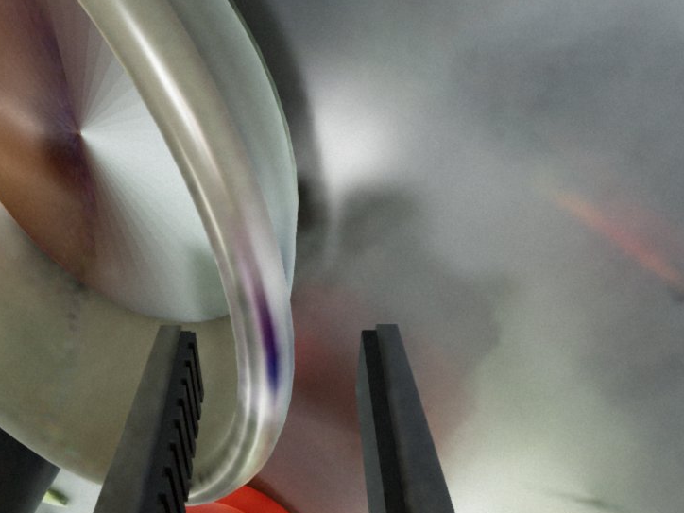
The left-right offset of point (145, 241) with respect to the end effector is 5.4 centimeters left.
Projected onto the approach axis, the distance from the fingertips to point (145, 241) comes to 8.7 centimeters.
